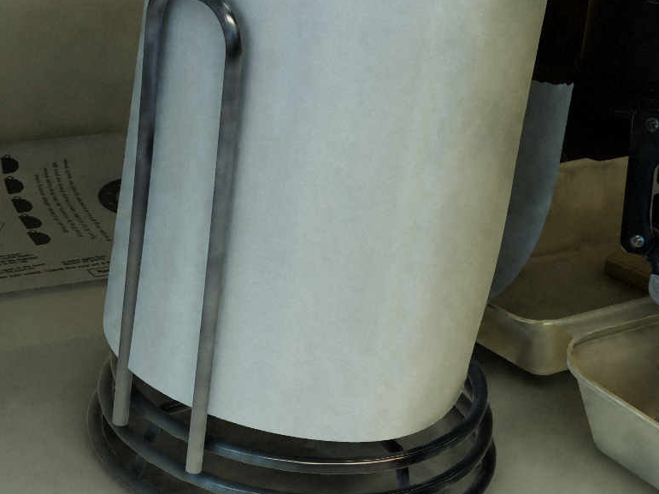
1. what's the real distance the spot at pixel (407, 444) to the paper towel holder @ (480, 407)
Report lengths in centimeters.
4.9 centimeters
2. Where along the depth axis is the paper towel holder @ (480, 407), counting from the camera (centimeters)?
96.1 centimeters
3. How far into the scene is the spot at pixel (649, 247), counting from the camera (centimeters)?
98.3 centimeters
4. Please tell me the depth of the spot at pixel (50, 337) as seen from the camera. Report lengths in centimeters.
104.7 centimeters
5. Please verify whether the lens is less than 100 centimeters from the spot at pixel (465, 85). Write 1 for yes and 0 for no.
1
